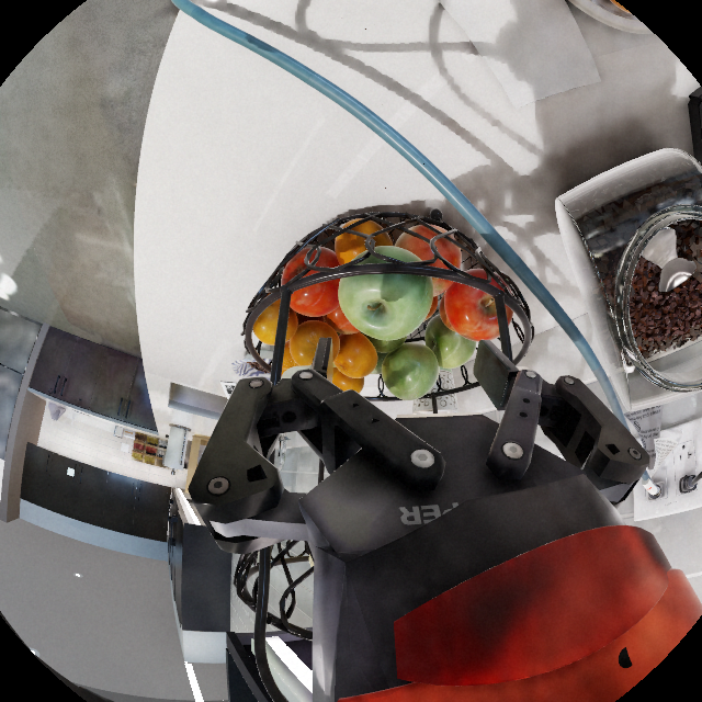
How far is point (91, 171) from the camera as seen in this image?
2.948 feet

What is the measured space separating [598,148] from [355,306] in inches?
10.12

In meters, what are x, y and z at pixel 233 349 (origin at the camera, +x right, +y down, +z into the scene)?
(-0.236, -0.003, 0.576)

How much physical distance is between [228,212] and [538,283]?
280 mm

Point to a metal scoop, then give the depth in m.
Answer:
[674,268], 0.143 m

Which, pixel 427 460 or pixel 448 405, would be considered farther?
pixel 448 405

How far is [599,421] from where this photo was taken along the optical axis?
0.082 m

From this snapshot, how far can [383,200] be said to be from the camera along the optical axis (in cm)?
25.3

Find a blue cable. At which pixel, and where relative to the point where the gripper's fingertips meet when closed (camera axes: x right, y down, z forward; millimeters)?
(552, 307), offset (87, -23, -19)

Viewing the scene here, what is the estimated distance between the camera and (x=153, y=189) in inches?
9.08

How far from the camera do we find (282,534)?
0.219ft

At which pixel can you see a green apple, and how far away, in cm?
(410, 295), 19.4 cm

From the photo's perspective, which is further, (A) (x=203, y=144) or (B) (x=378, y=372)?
(B) (x=378, y=372)

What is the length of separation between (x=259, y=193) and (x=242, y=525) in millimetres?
272

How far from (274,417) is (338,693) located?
92mm

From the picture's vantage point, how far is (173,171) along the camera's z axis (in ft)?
0.709

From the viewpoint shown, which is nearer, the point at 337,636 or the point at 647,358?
the point at 337,636

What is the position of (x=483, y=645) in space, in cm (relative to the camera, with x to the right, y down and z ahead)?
(1.4, 3.1, 1.8)

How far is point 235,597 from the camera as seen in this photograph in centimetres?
127.2

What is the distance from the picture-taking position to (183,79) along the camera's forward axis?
0.447 feet
